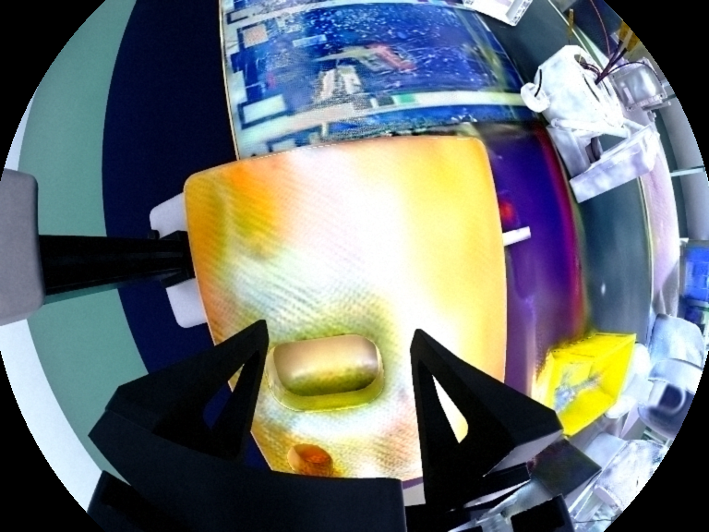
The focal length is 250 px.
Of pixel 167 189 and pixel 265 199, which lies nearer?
pixel 265 199

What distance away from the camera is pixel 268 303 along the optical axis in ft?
0.506

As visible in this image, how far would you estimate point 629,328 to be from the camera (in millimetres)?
285

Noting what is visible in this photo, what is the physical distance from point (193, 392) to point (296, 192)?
0.128 m

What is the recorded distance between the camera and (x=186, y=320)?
73.6 centimetres

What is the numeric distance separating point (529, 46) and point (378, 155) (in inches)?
16.22

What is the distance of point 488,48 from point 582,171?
0.213 m

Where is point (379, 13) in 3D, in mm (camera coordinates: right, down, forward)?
(33, -327, 206)

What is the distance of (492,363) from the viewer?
0.542ft

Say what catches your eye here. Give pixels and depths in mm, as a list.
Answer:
- white housing [564, 106]: 175 mm
- yellow parts bin [584, 399]: 228 mm

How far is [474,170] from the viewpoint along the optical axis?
0.155 m

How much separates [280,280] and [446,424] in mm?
123

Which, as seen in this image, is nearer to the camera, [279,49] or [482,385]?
[482,385]

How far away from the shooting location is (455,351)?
162 mm

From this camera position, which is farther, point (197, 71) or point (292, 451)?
point (197, 71)

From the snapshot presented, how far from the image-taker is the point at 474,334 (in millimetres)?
163

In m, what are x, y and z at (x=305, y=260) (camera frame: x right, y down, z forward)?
(-0.031, -0.003, 0.154)

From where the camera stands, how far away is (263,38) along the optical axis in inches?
7.75
